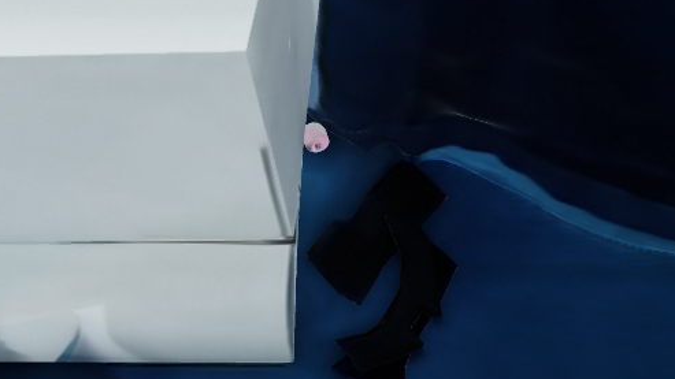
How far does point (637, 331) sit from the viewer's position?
0.83 metres

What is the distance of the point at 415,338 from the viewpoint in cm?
81.9

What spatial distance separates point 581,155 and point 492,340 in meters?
0.12

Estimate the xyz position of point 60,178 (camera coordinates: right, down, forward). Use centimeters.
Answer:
(-13.5, -0.5, 67.8)

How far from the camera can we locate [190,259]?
726mm

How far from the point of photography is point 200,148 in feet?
2.17

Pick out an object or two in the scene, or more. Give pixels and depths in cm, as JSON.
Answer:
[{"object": "white box", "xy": [175, 288], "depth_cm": 74.9}, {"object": "black cloth strip", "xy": [347, 249], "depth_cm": 86.0}]

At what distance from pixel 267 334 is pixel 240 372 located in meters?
0.04

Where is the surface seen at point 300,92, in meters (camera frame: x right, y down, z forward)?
(-0.020, -0.051, 0.738)

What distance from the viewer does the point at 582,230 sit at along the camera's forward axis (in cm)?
87.2

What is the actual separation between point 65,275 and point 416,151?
0.25 metres

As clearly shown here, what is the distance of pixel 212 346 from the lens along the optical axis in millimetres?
802

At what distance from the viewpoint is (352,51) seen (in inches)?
32.46

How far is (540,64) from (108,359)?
0.30 m

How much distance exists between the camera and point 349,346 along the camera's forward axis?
2.673 feet
